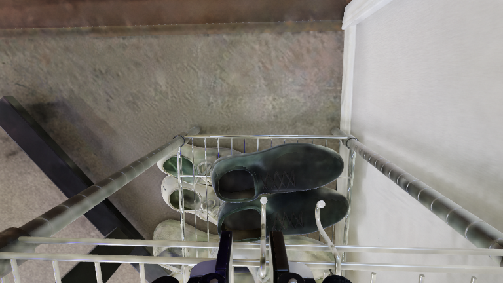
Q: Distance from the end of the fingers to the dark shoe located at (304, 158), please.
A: 15.3 in
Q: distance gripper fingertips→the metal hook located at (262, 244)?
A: 0.7 in
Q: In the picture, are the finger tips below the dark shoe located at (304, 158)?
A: Yes
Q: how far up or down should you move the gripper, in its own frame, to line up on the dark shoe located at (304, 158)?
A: Down: 2.4 in
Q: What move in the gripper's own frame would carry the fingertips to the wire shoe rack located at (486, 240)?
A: Right: 7.3 in / down: 1.0 in / forward: 1.5 in
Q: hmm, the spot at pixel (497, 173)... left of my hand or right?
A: Right
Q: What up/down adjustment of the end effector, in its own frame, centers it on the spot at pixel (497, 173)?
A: Up: 0.5 in
